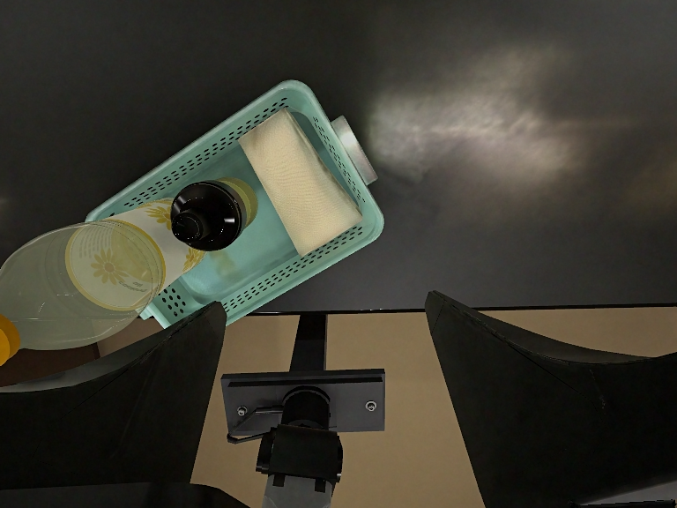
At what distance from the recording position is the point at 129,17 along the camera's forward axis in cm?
36.0

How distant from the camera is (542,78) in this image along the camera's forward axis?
0.381m

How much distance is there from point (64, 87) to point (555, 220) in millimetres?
577

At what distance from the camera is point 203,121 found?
0.390 m

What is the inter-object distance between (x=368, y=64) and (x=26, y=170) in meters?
0.404

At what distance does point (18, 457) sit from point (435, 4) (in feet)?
1.456

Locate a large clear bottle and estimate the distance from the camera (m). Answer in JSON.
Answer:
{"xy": [59, 283], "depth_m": 0.211}

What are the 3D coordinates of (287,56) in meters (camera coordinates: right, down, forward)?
(-0.054, -0.208, 0.372)

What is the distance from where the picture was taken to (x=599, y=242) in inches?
17.14

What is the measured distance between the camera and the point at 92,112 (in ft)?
1.266

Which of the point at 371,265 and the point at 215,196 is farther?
the point at 371,265

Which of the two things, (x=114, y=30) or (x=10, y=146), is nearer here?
(x=114, y=30)

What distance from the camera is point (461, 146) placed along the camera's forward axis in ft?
1.314

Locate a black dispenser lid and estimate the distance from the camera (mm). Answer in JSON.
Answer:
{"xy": [215, 216], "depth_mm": 314}

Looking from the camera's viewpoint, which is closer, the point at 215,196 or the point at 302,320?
the point at 215,196

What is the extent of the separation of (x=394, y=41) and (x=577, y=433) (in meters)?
0.397

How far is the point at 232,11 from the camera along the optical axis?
35.9cm

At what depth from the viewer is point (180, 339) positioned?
10.9 cm

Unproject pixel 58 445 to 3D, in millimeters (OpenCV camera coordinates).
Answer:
(-50, 34, 63)
